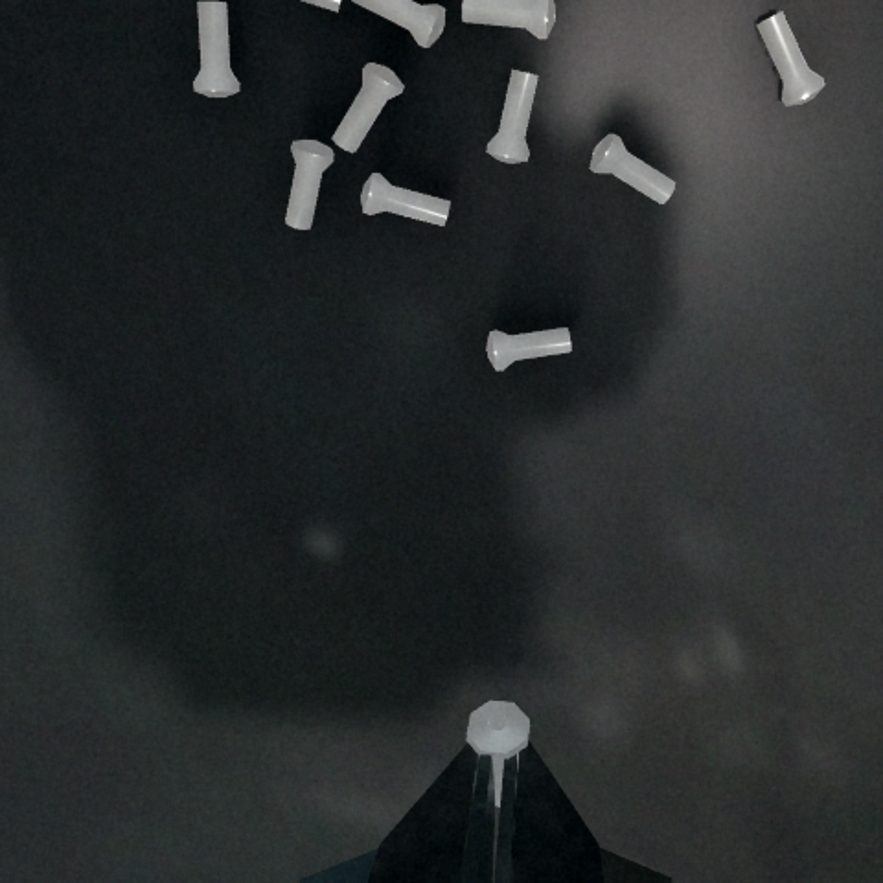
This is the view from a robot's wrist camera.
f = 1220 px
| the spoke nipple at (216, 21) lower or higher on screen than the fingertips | higher |
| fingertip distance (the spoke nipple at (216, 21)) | 0.104 meters |
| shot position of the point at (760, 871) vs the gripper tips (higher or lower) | lower |
